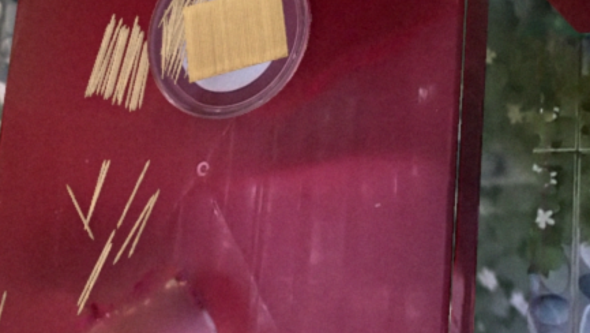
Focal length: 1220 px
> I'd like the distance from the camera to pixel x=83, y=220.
100 cm
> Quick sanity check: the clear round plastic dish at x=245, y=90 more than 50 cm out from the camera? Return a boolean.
True
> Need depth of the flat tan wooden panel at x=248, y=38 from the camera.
97 cm
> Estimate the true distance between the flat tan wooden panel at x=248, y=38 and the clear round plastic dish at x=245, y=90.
4 cm
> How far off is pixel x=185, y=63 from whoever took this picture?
99 cm
